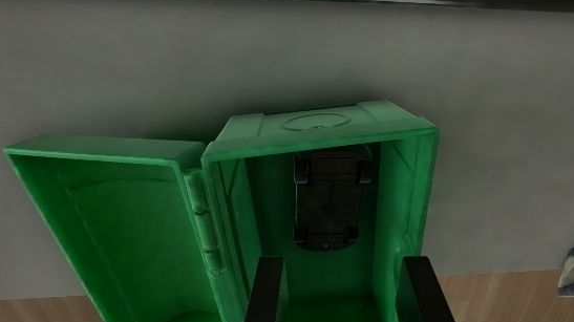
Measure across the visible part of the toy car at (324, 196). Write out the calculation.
Actual size ~ 3.1 cm
Opposite edges: (296, 196), (363, 197)
Size in pixels = sqrt((363 - 296)**2 + (197 - 196)**2) = 67 px
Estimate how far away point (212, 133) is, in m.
0.160
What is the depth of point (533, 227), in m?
0.218
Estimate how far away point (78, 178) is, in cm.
14.8
